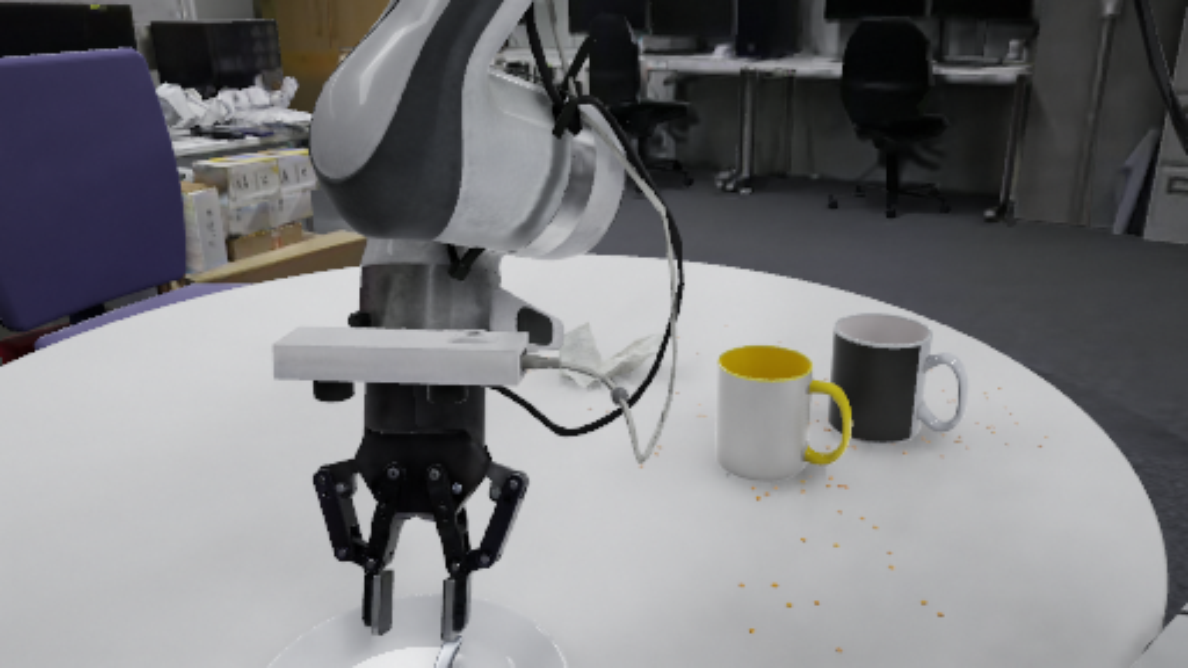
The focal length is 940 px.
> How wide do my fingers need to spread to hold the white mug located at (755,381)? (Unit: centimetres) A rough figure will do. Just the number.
11
